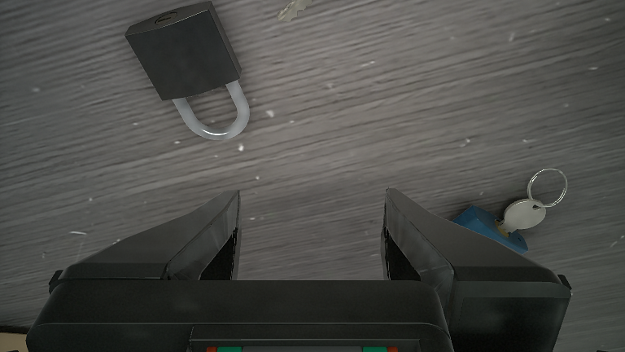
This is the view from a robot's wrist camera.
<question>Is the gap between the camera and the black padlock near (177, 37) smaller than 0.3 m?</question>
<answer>yes</answer>
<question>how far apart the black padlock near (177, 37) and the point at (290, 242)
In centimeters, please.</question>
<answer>12.1 cm</answer>
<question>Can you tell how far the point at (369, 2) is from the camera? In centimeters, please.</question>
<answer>19.2 cm</answer>
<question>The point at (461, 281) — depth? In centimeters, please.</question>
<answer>9.8 cm</answer>
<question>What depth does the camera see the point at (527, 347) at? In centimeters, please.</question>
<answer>10.7 cm</answer>
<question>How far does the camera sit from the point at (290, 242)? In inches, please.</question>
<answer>10.6 in</answer>
